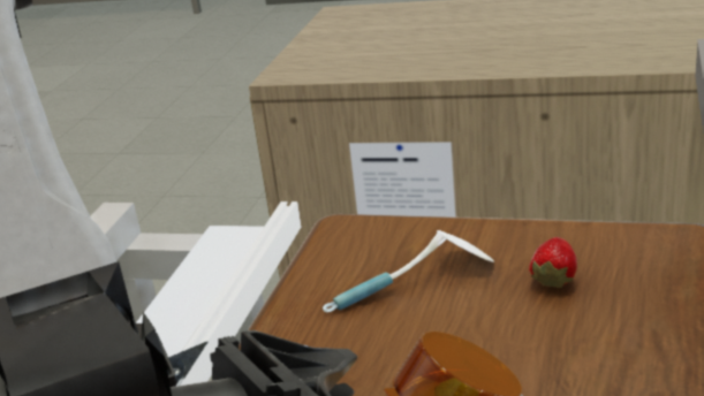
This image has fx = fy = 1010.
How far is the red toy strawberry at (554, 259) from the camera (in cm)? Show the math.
Real size ≈ 4.5 cm
Endpoints: (546, 286), (562, 238)
Size in pixels = √((562 − 546)² + (286 − 238)²) = 51 px
Distance from the camera = focal length × real size / size in pixels = 1010 × 4.5 / 51 = 89.1 cm
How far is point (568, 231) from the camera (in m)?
0.973
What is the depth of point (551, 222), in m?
0.993
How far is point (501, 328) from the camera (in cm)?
85.1
